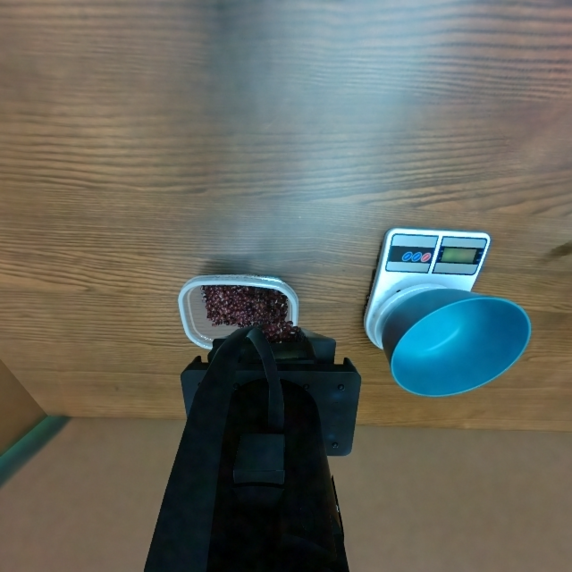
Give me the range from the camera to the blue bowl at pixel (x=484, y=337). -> That's 10.2 inches.
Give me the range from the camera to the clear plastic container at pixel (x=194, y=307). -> That's 10.1 inches.
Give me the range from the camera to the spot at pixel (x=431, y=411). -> That's 17.6 inches.
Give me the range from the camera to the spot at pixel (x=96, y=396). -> That's 16.6 inches.
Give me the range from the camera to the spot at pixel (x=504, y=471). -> That's 16.0 inches.
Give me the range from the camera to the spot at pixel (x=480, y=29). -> That's 7.2 inches.
